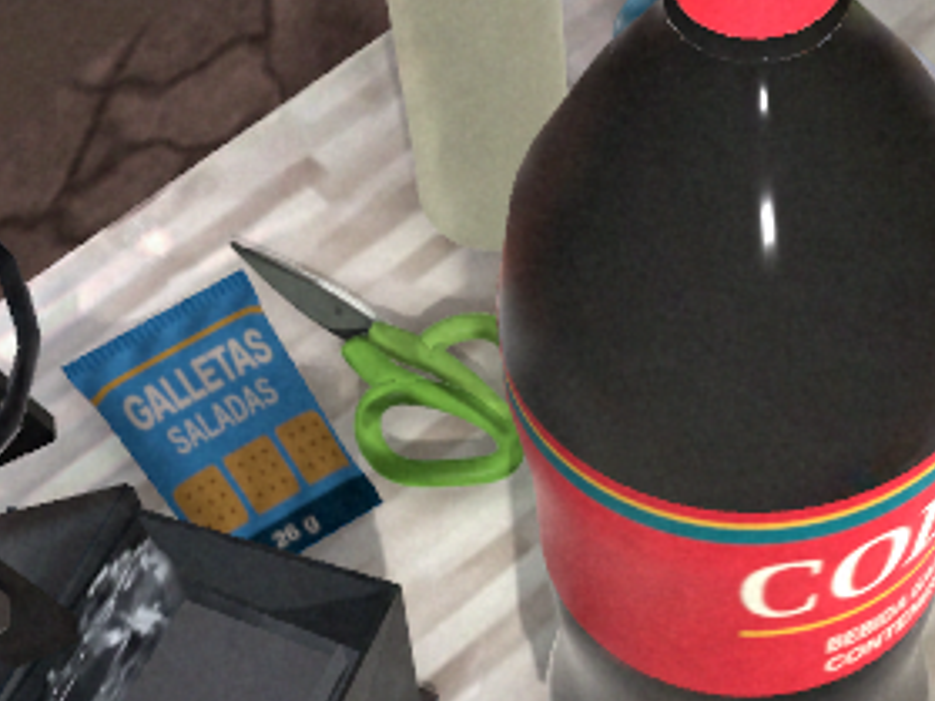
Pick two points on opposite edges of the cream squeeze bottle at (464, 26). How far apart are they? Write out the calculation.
Real size ≈ 5.3 cm
Opposite edges: (392, 30), (562, 22)
Size in the image = √((562 - 392)² + (30 - 22)²) = 170 px
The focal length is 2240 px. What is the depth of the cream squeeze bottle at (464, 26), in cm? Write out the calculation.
Distance from the camera = focal length × real size / size in the image = 2240 × 5.3 / 170 = 69.8 cm
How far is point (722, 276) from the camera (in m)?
0.410
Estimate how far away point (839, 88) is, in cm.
39.9
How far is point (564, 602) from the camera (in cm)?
53.9
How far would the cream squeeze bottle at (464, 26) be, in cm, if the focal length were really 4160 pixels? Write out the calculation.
Distance from the camera = focal length × real size / size in the image = 4160 × 5.3 / 170 = 129.7 cm
